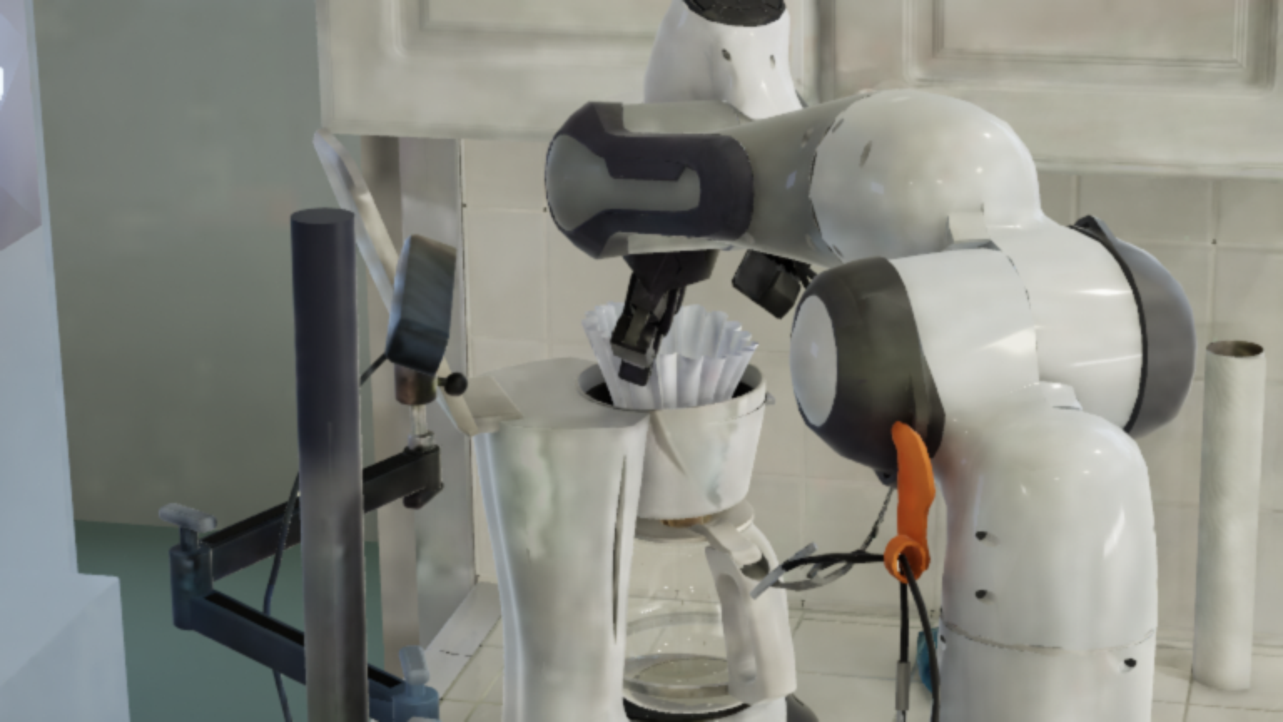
**Camera-to-tall white cylinder range?
a: 53 cm
b: 516 cm
c: 114 cm
d: 242 cm**
d

**Quick check: width of the tall white cylinder?
a: 5 cm
b: 8 cm**
a

**Need to know how long the tall white cylinder is before moving on.
a: 28 cm
b: 16 cm**
a

